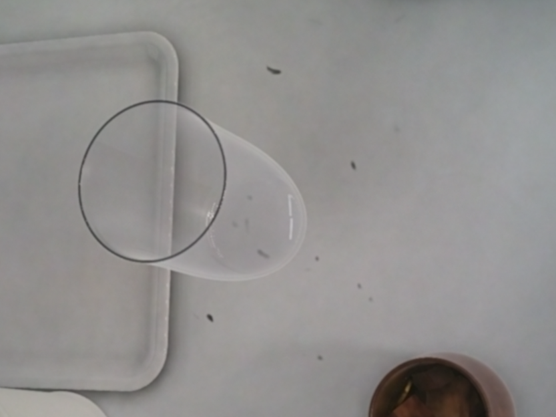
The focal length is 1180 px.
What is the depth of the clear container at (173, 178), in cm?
65.1
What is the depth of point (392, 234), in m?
0.721
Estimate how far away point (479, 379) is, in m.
0.617
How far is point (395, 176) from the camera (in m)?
0.725
